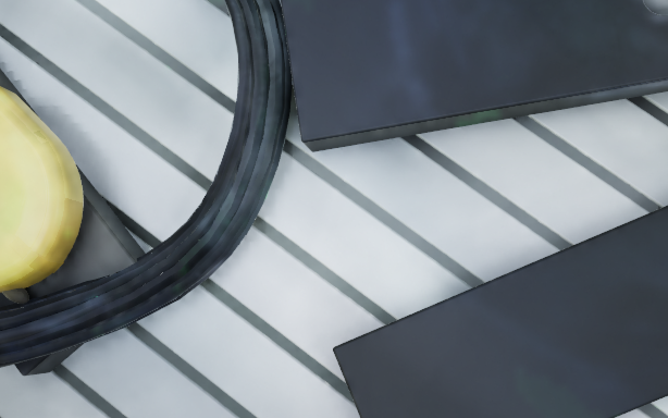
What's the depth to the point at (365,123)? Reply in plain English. The point at (365,123) sits about 31.2 cm away.
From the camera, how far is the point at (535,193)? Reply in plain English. About 32.1 cm.
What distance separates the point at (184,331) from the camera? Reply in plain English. Looks like 33.5 cm.
